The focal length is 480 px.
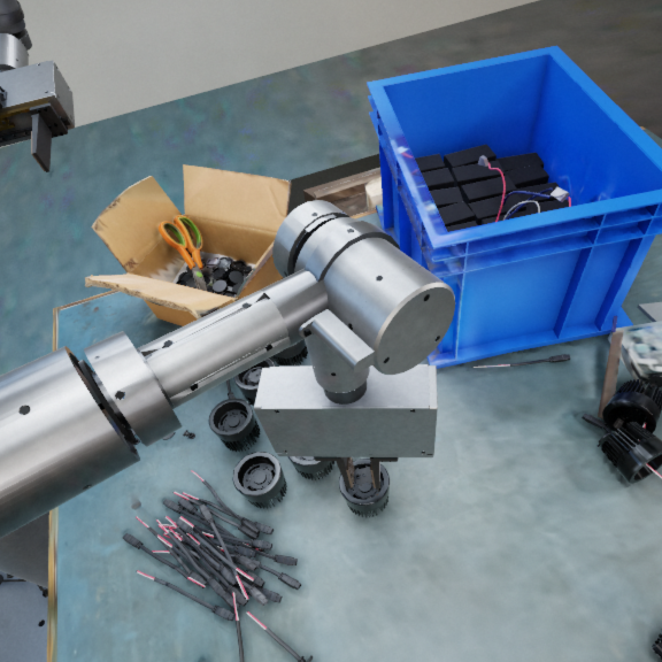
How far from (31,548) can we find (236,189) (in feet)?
2.185

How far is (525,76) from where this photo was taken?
0.819 m

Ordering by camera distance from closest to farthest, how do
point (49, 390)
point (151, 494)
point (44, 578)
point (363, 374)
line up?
point (49, 390)
point (363, 374)
point (151, 494)
point (44, 578)

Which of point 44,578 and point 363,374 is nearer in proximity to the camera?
point 363,374

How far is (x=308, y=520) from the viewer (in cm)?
56.6

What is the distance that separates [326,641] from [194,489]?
0.264m

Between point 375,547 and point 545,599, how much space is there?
0.638ft

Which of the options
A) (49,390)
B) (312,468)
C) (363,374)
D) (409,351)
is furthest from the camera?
(312,468)

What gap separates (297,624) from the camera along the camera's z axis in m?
0.483

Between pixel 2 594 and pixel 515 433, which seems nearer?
pixel 515 433

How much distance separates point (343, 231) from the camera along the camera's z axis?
9.92 inches

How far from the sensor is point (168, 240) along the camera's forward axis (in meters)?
0.830

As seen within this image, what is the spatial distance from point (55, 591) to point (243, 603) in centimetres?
24.1

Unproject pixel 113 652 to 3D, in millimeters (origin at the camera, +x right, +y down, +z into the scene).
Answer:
(-244, 361, 493)

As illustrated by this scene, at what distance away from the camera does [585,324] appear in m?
0.691

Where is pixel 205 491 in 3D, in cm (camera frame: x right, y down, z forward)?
(-16.6, 21.7, 61.5)

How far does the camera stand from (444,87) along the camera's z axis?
817 mm

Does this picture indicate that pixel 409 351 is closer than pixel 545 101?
Yes

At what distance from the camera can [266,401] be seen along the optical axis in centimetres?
39.1

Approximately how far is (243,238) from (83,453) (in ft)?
2.271

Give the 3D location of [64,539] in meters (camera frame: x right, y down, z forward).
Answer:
(-0.343, 0.273, 0.598)

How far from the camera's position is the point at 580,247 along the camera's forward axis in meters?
0.563
